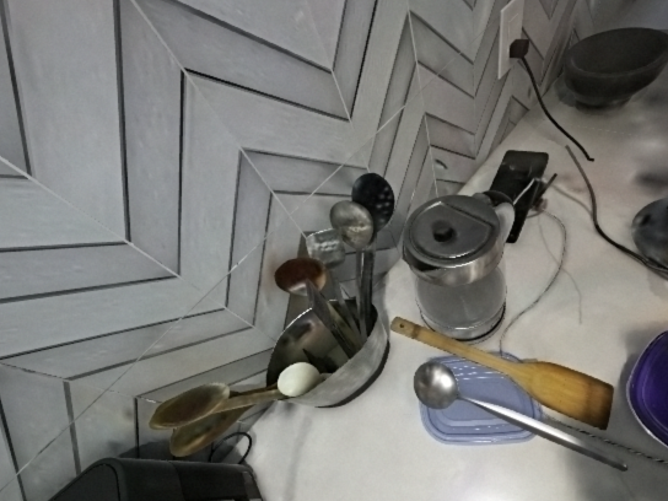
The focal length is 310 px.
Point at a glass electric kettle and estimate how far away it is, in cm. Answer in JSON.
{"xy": [473, 265], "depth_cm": 37.3}
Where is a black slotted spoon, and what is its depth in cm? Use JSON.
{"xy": [381, 192], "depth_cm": 41.1}
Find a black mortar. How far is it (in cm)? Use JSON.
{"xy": [607, 57], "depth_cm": 73.6}
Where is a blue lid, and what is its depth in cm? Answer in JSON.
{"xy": [475, 424], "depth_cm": 41.7}
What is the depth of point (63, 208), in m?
0.261
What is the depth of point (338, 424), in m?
0.542
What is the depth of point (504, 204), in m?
0.442
